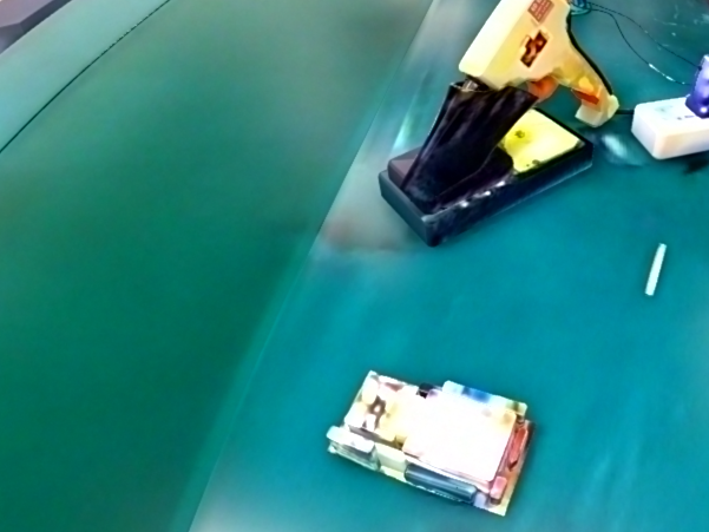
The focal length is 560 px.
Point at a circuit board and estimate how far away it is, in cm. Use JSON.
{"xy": [459, 454], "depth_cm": 22.8}
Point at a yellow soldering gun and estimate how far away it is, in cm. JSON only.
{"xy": [518, 43], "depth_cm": 31.8}
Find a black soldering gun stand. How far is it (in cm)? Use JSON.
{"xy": [467, 164], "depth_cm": 33.7}
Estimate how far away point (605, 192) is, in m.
0.371
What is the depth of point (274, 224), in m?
0.379
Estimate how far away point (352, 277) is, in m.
0.335
